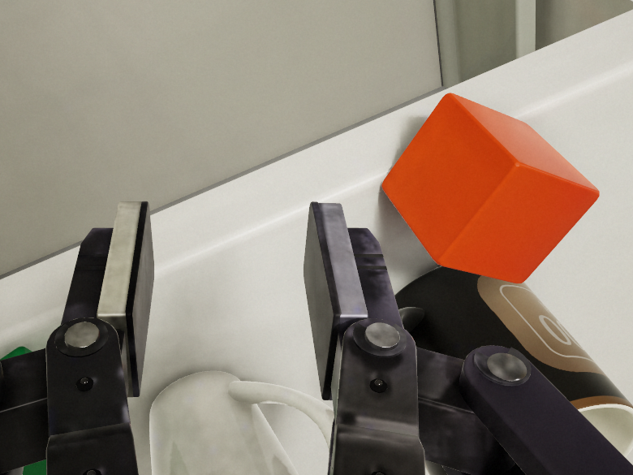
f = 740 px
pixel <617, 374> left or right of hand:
right
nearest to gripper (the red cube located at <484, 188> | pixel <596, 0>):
red cube located at <484, 188>
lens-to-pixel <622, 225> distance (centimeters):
38
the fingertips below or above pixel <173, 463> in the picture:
above
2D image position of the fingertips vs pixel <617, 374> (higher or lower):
higher
